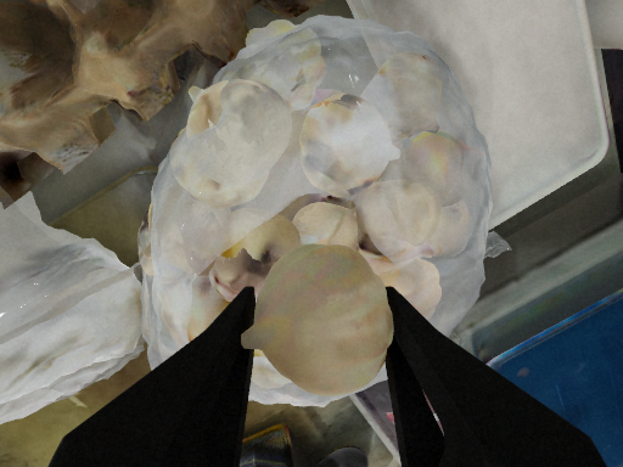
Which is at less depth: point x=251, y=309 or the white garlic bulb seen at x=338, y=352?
the white garlic bulb seen at x=338, y=352
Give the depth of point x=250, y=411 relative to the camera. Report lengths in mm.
362 millimetres
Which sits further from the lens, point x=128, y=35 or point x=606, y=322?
point x=606, y=322
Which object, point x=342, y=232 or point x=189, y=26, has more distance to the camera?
point x=342, y=232
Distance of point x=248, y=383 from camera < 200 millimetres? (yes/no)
yes
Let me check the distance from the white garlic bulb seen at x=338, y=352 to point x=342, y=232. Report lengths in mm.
109 millimetres
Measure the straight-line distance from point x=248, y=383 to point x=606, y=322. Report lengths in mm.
276 millimetres
